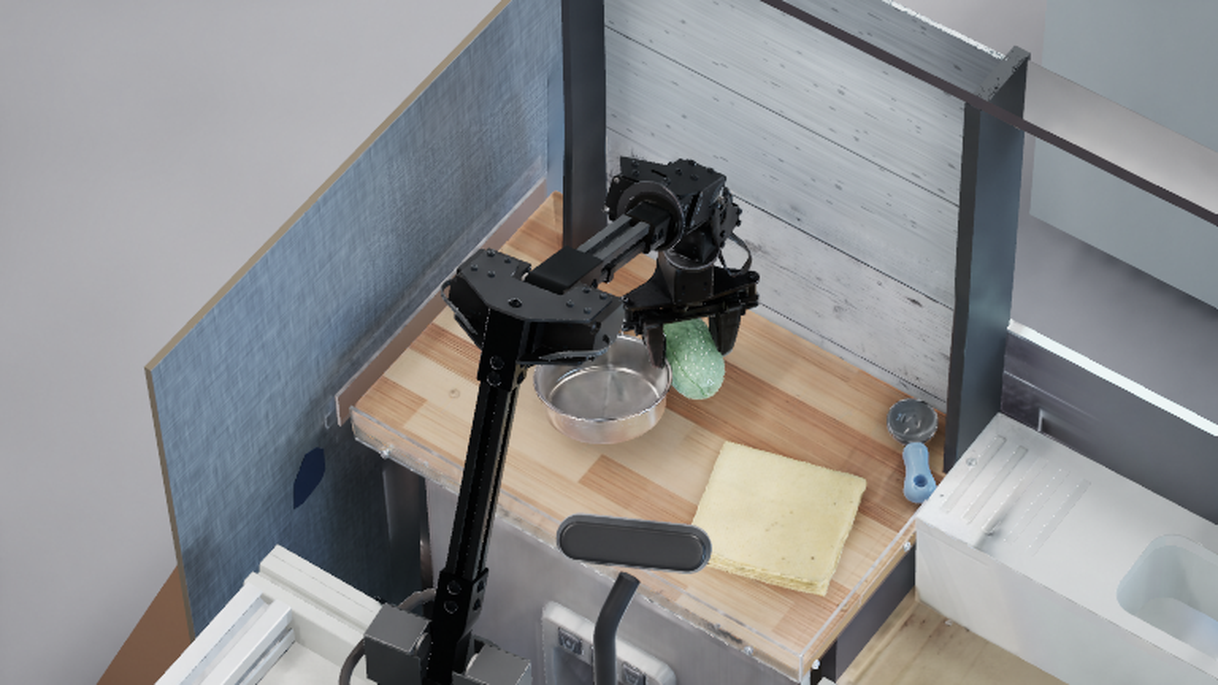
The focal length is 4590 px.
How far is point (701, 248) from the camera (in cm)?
313.7
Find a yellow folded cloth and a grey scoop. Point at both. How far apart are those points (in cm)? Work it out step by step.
Yellow folded cloth: pixel (793, 506), depth ≈ 320.9 cm
Grey scoop: pixel (911, 419), depth ≈ 325.5 cm
Gap in the image plane ≈ 10.4 cm
Depth gap = 325.5 - 320.9 = 4.6 cm
Total distance = √(gap in the image plane² + depth gap²) = √(10.4² + 4.6²) = 11.4 cm
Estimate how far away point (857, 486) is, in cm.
321.8
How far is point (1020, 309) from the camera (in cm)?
398.8
